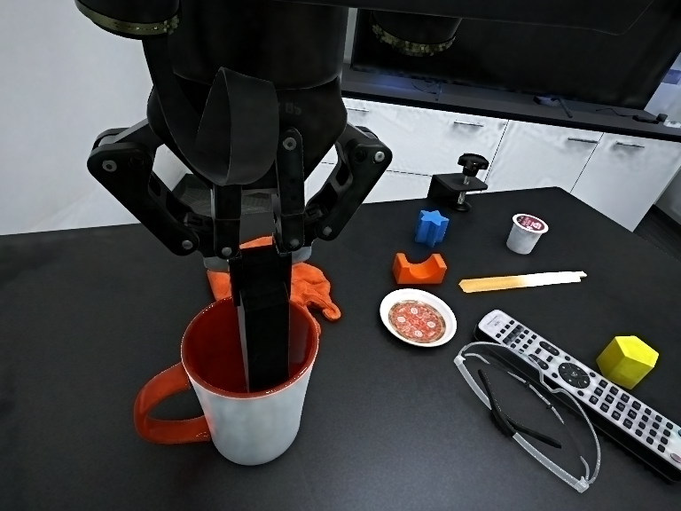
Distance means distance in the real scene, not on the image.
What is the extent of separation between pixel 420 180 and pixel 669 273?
55.66 inches

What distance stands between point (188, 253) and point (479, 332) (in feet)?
1.09

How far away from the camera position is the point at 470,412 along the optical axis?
35.2 centimetres

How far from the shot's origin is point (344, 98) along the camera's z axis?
5.538 feet

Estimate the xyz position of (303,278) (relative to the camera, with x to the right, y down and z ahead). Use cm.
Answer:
(-4.6, 2.8, 46.4)

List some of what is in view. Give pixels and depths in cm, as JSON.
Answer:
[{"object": "blue star block", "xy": [429, 229], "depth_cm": 55.1}, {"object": "clear safety glasses", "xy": [485, 352], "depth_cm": 39.4}, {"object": "white coffee pod", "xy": [522, 232], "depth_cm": 55.2}, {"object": "black clamp", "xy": [447, 181], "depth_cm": 64.5}, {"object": "small dish", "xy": [431, 328], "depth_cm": 42.4}, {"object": "white mug", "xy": [203, 357], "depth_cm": 27.7}]

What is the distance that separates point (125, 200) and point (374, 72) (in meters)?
1.80

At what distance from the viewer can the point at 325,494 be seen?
0.932 feet

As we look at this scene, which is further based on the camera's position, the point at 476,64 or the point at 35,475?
the point at 476,64

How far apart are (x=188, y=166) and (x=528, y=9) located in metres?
0.14

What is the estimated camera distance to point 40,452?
285mm

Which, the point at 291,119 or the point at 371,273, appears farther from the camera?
the point at 371,273

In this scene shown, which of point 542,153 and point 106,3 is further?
point 542,153

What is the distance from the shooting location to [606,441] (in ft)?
1.13

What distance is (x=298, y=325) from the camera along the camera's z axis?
0.29 meters

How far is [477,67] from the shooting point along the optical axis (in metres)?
1.73

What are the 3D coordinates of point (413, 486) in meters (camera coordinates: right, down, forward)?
(0.058, 0.182, 0.295)

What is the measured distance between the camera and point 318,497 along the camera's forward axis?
0.28m
